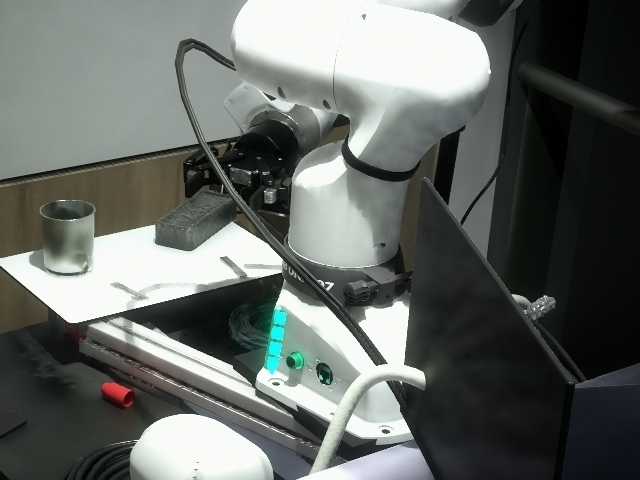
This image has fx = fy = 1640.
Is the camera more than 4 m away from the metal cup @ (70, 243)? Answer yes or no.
No
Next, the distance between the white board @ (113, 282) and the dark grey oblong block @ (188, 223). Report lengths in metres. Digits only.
0.15
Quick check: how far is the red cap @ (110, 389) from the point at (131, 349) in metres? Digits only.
0.05
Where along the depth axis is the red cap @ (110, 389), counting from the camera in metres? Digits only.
1.70
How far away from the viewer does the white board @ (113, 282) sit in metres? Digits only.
1.83
